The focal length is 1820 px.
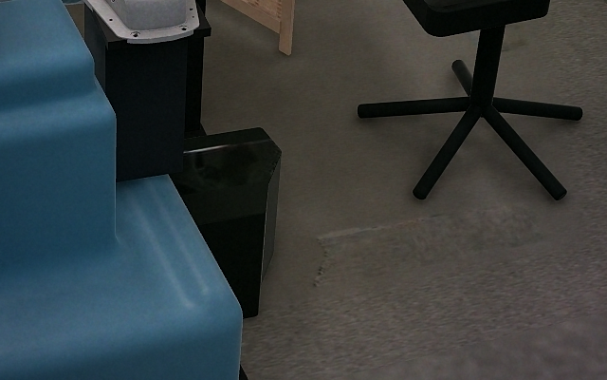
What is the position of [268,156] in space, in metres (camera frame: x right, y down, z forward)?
(-0.066, -0.064, 3.447)

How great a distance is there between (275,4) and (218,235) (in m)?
0.955

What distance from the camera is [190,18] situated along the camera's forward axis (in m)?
2.937

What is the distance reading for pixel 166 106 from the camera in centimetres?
308.9

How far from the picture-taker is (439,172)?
379.9 cm

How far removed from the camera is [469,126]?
3.859 m

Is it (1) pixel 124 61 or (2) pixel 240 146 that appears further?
(2) pixel 240 146

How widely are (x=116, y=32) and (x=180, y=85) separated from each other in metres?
0.213

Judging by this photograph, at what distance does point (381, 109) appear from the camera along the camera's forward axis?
3.960 metres

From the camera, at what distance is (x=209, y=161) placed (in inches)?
134.66

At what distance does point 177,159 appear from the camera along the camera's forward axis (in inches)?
124.79

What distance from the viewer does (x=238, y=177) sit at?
339.1 cm

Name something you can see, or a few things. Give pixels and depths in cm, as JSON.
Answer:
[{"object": "office chair", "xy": [500, 14], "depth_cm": 357.5}]

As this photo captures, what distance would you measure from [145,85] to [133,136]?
0.342ft

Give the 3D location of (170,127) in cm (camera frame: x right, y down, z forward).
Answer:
(-22.8, -10.6, 312.0)

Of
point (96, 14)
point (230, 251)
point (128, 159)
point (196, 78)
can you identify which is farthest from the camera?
point (196, 78)

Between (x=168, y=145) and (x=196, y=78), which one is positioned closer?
(x=168, y=145)

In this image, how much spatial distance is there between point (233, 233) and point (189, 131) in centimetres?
59.4
